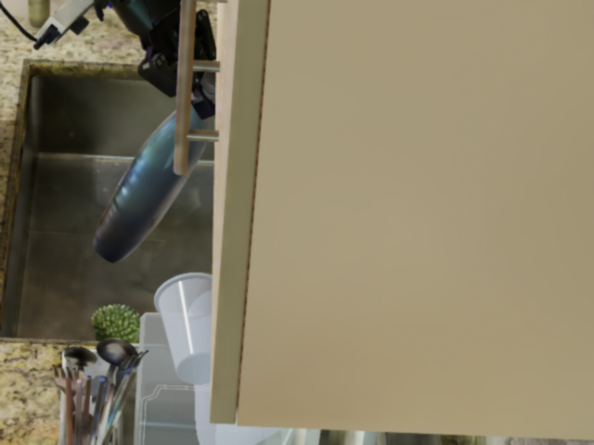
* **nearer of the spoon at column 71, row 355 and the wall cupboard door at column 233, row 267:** the wall cupboard door
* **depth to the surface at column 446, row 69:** 1.4 m
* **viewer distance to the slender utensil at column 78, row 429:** 2.2 m
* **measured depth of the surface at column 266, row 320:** 1.6 m
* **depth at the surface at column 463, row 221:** 1.5 m
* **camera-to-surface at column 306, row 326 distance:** 1.6 m
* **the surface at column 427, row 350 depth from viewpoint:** 1.6 m
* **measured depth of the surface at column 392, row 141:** 1.5 m
